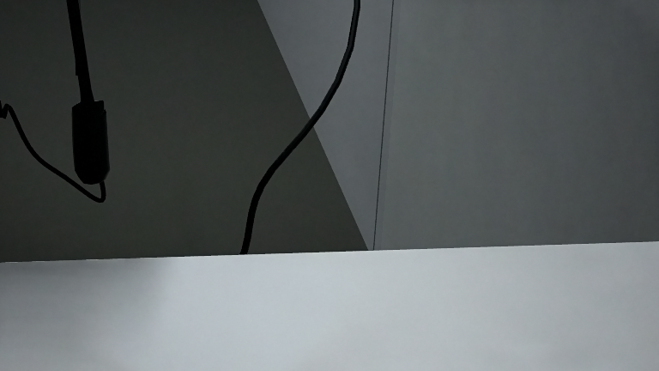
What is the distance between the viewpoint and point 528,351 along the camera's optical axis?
27.8cm

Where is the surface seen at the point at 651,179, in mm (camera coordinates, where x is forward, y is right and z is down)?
(823, 219, -4)

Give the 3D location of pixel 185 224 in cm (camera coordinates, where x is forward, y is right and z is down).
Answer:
(176.2, -20.9, 5.7)

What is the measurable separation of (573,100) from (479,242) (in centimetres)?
28.2

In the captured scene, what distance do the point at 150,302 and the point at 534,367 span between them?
9.1 cm

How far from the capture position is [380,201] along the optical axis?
5.370 ft

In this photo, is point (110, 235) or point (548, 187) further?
point (110, 235)

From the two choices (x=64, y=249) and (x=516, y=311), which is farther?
(x=64, y=249)

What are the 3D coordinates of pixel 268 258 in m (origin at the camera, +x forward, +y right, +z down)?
(0.313, -0.016, 0.019)

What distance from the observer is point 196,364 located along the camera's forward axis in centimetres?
26.5

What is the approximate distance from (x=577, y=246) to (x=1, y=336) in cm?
15.4

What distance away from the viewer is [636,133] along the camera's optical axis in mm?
845

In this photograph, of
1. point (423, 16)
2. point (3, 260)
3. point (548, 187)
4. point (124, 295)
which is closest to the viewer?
point (124, 295)

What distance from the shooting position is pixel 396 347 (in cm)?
27.7

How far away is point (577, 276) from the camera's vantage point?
0.31 metres

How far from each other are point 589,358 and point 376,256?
66 mm

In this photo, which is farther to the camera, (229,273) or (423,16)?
(423,16)

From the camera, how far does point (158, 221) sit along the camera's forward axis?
1.77 m

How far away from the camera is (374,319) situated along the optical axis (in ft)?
0.94

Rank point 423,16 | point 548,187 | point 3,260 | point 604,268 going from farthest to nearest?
point 3,260 > point 423,16 > point 548,187 > point 604,268

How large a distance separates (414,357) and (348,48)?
33.5cm

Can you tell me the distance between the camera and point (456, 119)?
1278 millimetres

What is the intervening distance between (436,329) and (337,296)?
27 mm
